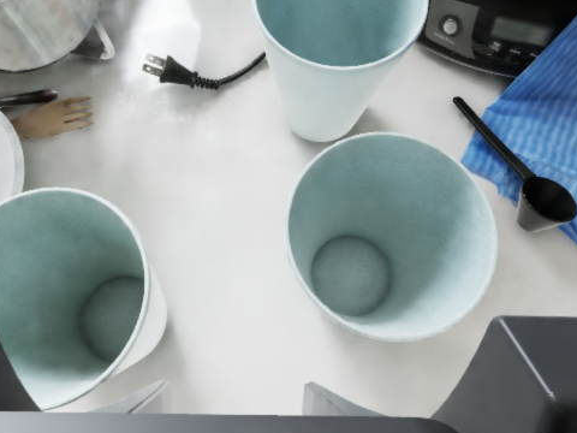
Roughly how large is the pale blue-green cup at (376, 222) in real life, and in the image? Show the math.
True size ≈ 9.0 cm
Opposite edges: (312, 158), (467, 313)
Size in pixels = √((467 − 312)² + (313 − 158)²) = 219 px
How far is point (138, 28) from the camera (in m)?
0.418
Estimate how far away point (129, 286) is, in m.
0.339
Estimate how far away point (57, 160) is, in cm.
37.7
